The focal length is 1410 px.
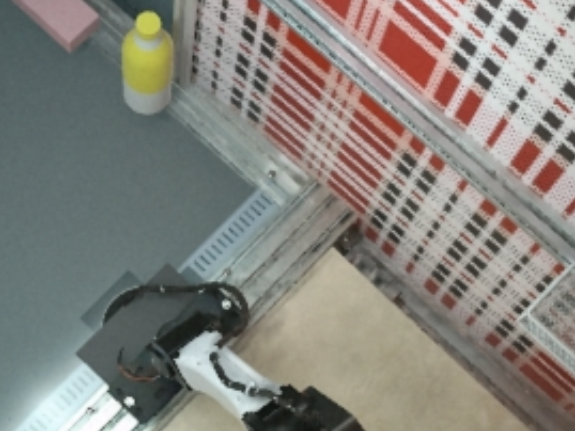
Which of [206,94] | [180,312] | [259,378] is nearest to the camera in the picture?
[259,378]

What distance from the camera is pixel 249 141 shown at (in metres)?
1.96

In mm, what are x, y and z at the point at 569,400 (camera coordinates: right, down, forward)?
(377, 247, 1884)

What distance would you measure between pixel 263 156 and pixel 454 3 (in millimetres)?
642

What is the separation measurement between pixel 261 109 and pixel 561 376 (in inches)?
20.83

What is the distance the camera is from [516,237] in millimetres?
1628

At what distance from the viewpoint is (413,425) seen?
1.85 metres

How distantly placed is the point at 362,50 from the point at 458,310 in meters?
0.52

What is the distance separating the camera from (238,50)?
1.80 meters

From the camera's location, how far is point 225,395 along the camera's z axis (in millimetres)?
1573

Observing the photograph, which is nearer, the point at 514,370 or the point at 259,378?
the point at 259,378

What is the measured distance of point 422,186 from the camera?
1.71 metres

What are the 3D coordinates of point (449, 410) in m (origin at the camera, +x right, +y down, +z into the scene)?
(0.215, 0.259, 1.860)

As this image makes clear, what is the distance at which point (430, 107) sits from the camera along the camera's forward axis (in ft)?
5.01

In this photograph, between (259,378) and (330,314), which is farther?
(330,314)

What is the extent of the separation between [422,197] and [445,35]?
1.192ft

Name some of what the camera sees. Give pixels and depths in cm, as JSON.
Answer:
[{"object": "pink box", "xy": [58, 9], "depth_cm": 194.8}]

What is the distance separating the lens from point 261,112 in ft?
6.22
